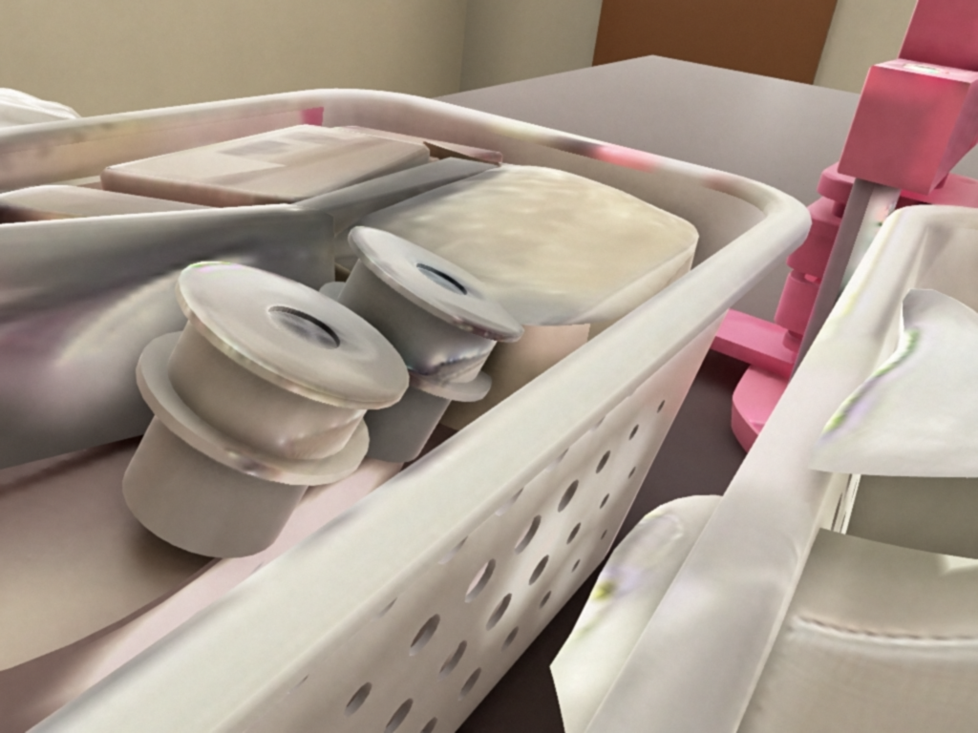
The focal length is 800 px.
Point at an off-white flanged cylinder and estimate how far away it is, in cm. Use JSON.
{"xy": [294, 419], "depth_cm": 12.5}
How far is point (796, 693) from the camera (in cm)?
8.7
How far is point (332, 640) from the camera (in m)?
0.084
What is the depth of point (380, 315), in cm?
16.0
